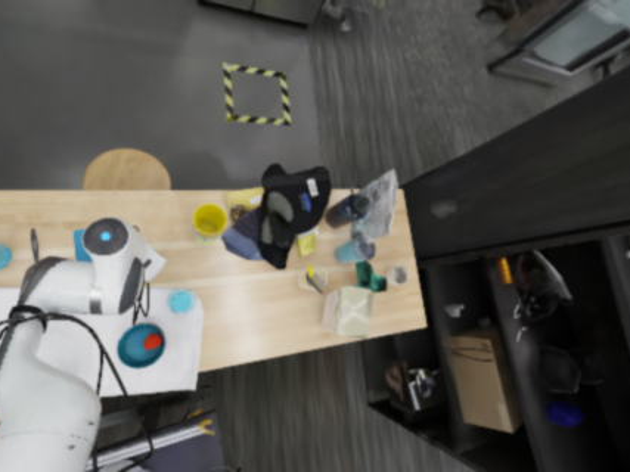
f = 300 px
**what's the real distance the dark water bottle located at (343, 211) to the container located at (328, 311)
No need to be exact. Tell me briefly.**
Looks like 0.36 metres.

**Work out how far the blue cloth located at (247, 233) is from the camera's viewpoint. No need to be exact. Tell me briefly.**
It's roughly 1.05 metres from the lens.

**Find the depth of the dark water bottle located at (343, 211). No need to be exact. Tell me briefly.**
Depth: 1.06 metres.

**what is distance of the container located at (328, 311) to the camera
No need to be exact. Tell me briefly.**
Around 1.07 metres.

